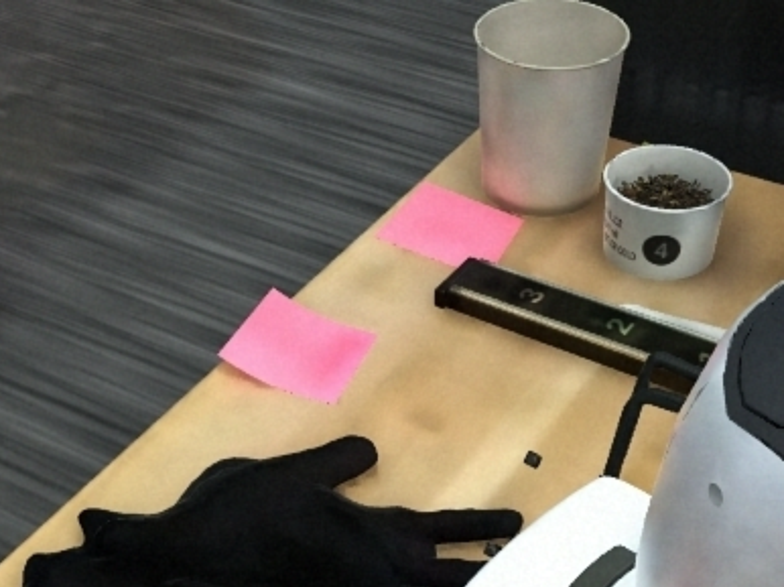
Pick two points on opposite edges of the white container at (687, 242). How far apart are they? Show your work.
Physical size ≈ 7.2 cm
Edge pixels: (605, 212), (722, 212)
Size in the image = 722 - 605 = 117 px
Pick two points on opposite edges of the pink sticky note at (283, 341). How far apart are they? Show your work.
Physical size ≈ 7.6 cm
Edge pixels: (244, 324), (353, 373)
Size in the image = sqrt((353 - 244)^2 + (373 - 324)^2) = 120 px
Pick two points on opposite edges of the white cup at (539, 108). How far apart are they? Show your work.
Physical size ≈ 8.7 cm
Edge pixels: (479, 108), (612, 108)
Size in the image = 612 - 479 = 133 px
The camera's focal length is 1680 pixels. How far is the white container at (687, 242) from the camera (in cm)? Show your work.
Distance = focal length * physical size / size in the image = 1680 * 7.2 / 117 = 103.4 cm
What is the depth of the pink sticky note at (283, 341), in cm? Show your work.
Distance = focal length * physical size / size in the image = 1680 * 7.6 / 120 = 106.4 cm
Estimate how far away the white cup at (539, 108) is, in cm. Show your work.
Distance = focal length * physical size / size in the image = 1680 * 8.7 / 133 = 109.9 cm
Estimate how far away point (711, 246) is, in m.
1.08
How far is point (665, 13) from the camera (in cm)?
141.5
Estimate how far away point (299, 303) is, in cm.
107.6
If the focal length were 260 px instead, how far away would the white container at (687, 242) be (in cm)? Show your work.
Distance = focal length * physical size / size in the image = 260 * 7.2 / 117 = 16.0 cm
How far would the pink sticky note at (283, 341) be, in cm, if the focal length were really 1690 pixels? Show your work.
Distance = focal length * physical size / size in the image = 1690 * 7.6 / 120 = 107.0 cm
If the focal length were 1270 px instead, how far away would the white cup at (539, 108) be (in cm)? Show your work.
Distance = focal length * physical size / size in the image = 1270 * 8.7 / 133 = 83.1 cm
